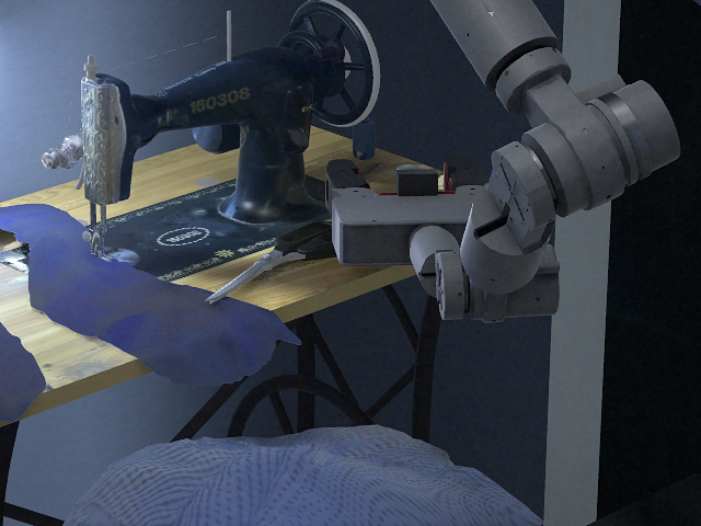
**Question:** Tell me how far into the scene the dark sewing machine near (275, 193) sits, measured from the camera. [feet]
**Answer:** Its depth is about 10.1 feet.

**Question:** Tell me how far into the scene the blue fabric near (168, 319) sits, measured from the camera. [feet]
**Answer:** Its depth is about 9.2 feet.

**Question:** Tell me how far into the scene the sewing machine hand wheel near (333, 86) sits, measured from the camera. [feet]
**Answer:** Its depth is about 10.1 feet.

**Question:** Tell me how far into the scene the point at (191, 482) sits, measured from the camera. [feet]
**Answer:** Its depth is about 8.8 feet.

